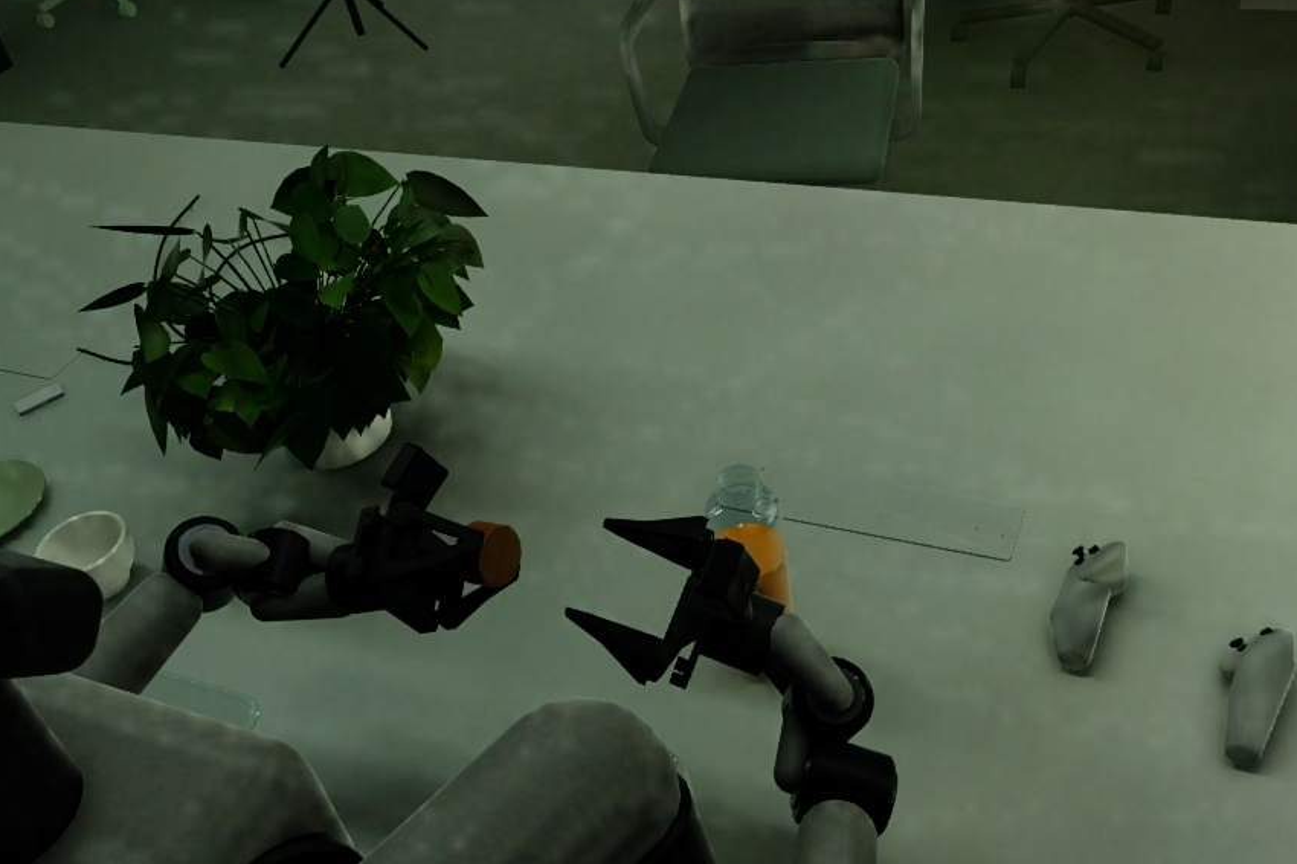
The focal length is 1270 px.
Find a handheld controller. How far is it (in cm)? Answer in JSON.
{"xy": [1074, 623], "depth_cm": 108.8}
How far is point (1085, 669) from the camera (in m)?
1.09
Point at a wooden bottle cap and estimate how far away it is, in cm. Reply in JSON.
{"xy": [495, 571], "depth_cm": 95.2}
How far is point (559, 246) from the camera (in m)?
1.74
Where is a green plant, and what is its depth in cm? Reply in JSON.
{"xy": [270, 394], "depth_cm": 120.2}
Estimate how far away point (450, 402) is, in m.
1.52
